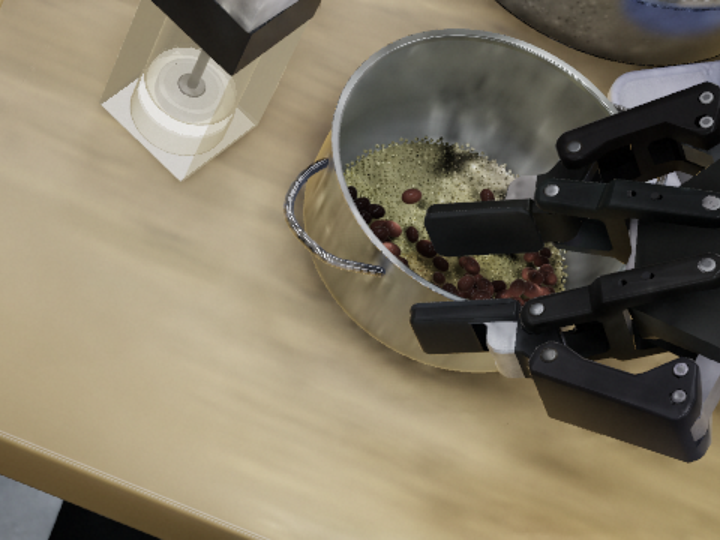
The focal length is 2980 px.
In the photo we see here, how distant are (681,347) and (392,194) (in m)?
0.170

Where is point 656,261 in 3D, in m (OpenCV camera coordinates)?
(0.097, -0.003, 0.971)

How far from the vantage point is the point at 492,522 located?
40.79 inches

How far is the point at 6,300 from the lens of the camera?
102.3 cm

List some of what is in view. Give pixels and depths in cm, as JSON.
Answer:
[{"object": "silver metal pot", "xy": [545, 95], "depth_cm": 109.3}, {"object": "small greenish-yellow grains", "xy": [405, 164], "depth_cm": 110.0}, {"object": "red bean", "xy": [467, 284], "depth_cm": 107.0}]

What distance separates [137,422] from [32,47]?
0.155 metres

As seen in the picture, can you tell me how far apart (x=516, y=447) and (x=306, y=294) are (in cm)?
9.2

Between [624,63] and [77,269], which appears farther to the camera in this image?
[624,63]

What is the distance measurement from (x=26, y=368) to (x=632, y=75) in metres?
0.274

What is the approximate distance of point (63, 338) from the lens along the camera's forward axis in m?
1.022

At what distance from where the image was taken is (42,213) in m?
1.046

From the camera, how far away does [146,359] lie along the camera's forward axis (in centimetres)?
102.8

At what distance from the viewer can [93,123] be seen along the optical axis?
1073 mm

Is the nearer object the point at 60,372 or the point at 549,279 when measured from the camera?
the point at 60,372

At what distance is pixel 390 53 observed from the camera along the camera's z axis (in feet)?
3.476

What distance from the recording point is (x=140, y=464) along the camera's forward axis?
100.6cm

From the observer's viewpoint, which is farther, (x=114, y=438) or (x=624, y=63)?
(x=624, y=63)

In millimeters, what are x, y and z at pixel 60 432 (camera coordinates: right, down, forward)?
(-101, 55, 1003)
